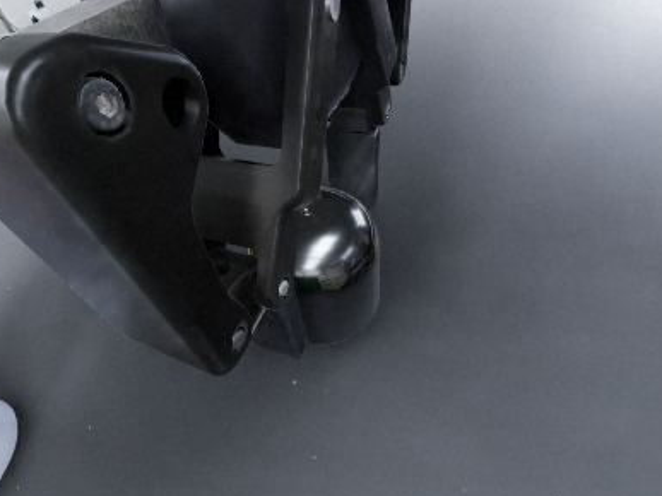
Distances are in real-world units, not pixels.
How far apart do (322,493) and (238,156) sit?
0.215 metres

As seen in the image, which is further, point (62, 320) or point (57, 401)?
point (62, 320)

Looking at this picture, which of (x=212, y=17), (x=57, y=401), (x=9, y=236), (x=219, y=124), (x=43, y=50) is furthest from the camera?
(x=9, y=236)

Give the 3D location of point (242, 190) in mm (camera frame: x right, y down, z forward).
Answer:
(-20, -12, 76)

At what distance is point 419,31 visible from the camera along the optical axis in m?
0.376

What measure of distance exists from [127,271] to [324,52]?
54mm

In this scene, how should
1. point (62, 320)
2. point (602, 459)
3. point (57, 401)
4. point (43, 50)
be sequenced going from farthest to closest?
1. point (62, 320)
2. point (57, 401)
3. point (602, 459)
4. point (43, 50)

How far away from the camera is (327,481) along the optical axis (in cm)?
11.3

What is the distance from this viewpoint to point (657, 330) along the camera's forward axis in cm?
14.3

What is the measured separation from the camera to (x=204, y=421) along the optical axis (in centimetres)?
12.8

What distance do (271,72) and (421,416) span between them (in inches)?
4.68

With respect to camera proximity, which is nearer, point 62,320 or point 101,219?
point 101,219

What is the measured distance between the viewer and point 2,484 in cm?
11.6

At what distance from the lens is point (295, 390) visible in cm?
13.5

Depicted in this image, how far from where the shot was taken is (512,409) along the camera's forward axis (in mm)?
126

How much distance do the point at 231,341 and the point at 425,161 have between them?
19.3 centimetres

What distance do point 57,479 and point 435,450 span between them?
0.454 feet

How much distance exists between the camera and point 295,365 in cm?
14.2

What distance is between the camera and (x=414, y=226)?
0.192 meters

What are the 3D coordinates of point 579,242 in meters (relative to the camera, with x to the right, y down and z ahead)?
(0.113, -0.001, 0.176)

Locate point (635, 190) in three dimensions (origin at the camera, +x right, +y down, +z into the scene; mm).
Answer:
(151, -27, 196)

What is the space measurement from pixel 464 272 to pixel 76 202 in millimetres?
161

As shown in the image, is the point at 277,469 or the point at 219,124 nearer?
the point at 219,124
